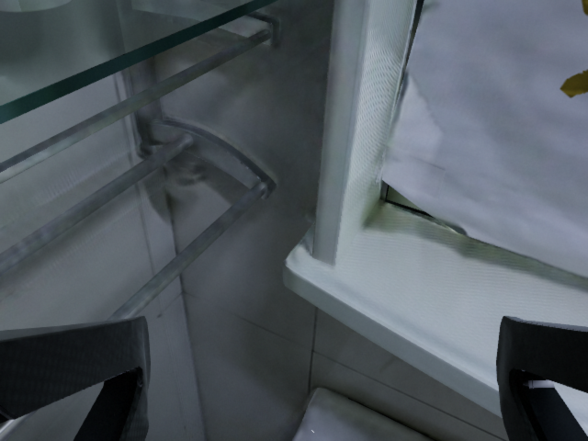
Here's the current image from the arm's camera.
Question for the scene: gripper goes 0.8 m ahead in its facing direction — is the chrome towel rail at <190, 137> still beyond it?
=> nope
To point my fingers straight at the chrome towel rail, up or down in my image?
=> up
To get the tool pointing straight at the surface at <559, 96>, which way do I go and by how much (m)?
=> 0.144 m to the right, then 0.054 m up
